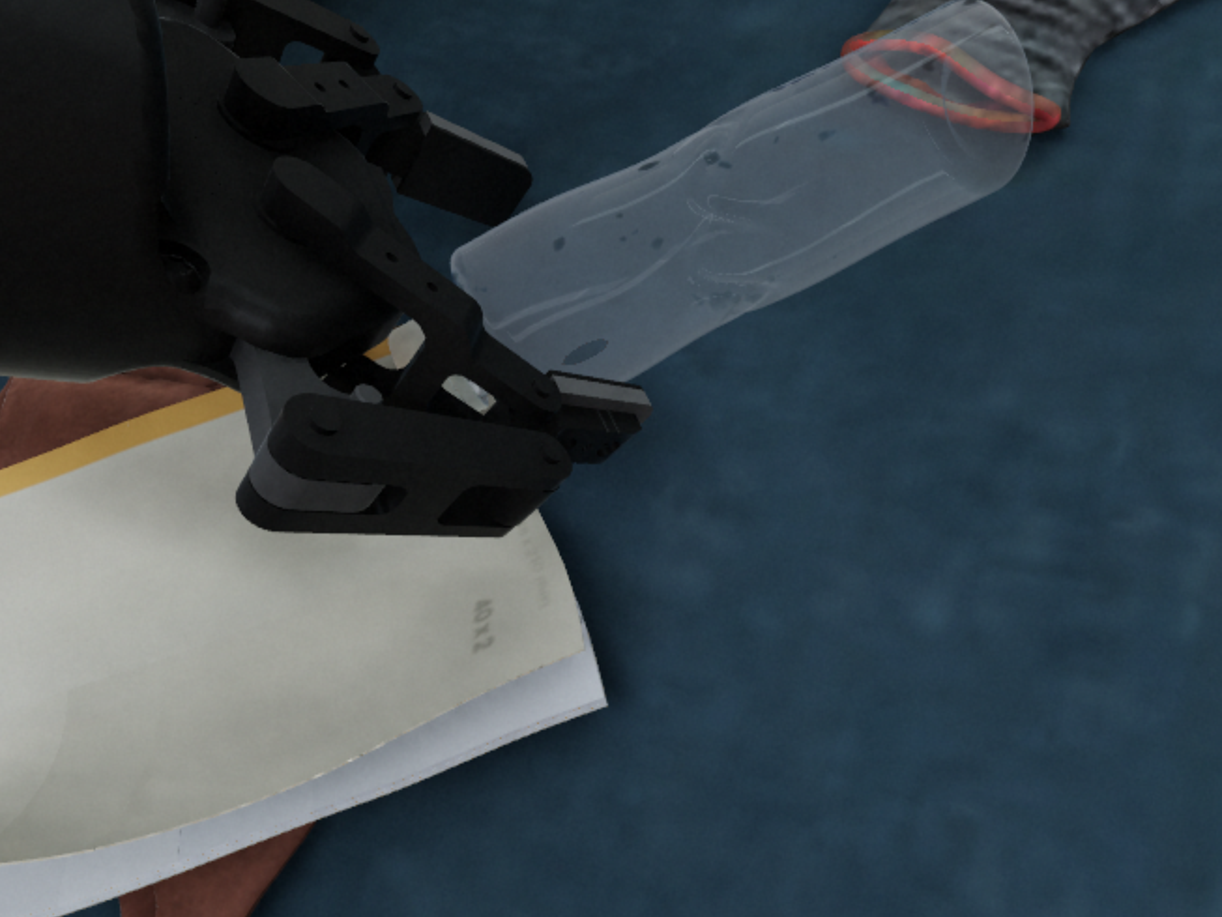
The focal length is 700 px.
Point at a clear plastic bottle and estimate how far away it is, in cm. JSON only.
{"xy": [902, 115], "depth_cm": 17.9}
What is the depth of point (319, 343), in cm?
12.6
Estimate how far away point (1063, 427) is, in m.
0.204
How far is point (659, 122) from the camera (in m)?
0.253
